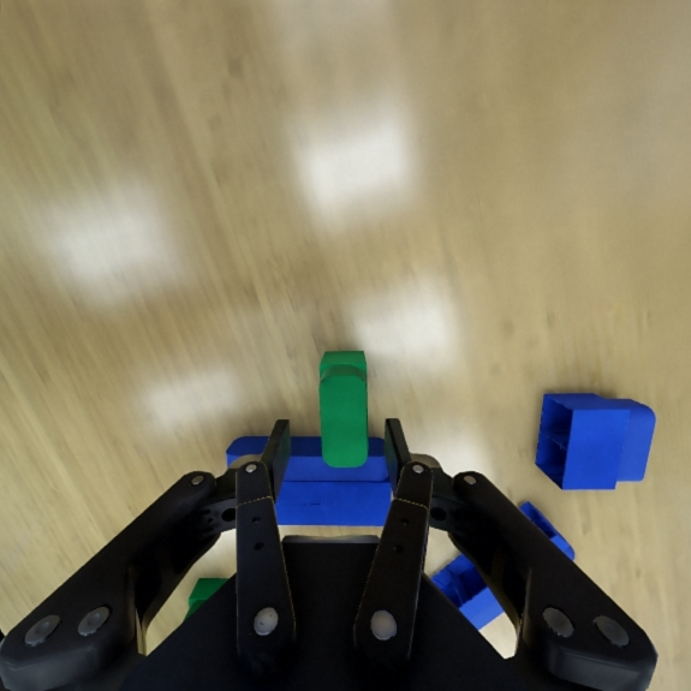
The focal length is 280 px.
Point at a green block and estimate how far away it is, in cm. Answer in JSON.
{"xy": [347, 399], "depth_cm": 16.7}
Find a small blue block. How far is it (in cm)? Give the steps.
Pixel: (611, 448)
Opposite edges: (589, 490), (601, 396)
Apparent size = sqrt((601 - 589)^2 + (490 - 396)^2) = 95 px
True size: about 6.8 cm
Distance = focal length * true size / apparent size = 280 * 6.8 / 95 = 20.0 cm
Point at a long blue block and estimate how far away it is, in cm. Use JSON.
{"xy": [291, 512], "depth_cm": 21.4}
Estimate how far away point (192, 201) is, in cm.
20.2
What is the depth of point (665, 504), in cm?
24.2
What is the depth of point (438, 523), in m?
0.108
